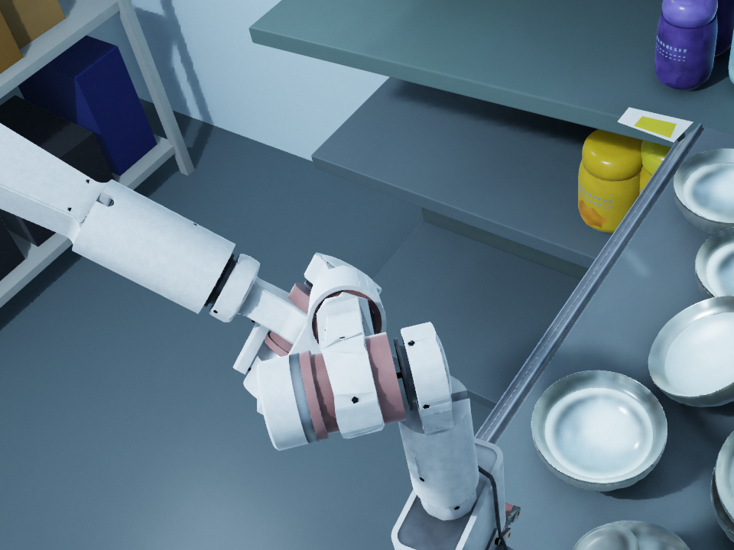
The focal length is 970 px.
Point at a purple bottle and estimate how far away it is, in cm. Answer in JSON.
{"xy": [694, 57], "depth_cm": 130.7}
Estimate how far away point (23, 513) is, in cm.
213.6
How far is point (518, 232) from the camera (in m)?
1.762
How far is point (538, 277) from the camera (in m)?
2.304
